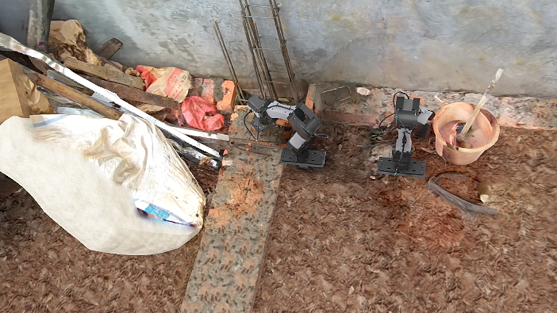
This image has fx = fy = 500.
farther from camera: the large white sack at (138, 175) or the torn paper bag at (155, 85)?
The torn paper bag

Where along the depth axis is the long white strip at (11, 43), counting from the camera?
2.20 meters

I need the actual distance from the orange-tan bucket at (471, 146) to the torn paper bag at (155, 85), not the on-screen one.
1.59 meters

Give the 3D distance separating the rusty steel rebar cage at (278, 35) and the large white sack at (138, 175).
0.87 meters

Point (542, 63): less than 1 meter from camera? Write 1 for yes and 0 for no.
0

What is the distance between the weathered wooden plank at (86, 67) and the grey hose at (470, 207), measured point to point?
1.90 meters

